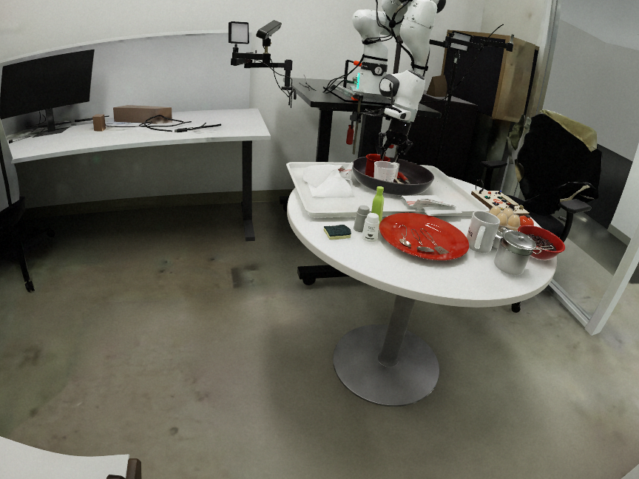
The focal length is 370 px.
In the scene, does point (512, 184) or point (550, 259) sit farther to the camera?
point (512, 184)

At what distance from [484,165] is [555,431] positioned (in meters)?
1.473

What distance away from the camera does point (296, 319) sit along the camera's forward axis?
5.769 ft

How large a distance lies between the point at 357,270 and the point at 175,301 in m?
1.254

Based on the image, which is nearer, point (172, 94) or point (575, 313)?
point (575, 313)

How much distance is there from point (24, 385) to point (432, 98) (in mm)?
2676

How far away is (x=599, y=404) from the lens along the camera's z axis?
4.304 ft

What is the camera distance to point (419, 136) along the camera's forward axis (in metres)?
2.355

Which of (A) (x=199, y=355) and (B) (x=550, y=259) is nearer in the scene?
(B) (x=550, y=259)

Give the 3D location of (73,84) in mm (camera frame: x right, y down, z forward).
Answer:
(-1533, -989, 1849)

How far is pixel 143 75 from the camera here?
84.53 inches

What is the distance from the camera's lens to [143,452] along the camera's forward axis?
1.058 metres

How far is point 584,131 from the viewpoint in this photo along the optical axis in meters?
1.665

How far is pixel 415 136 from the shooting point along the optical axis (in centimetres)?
241.3

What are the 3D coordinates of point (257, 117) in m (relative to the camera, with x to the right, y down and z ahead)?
(-0.379, -0.754, 2.203)

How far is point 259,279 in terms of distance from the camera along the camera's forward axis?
6.596ft

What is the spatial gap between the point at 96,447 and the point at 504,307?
2123 mm
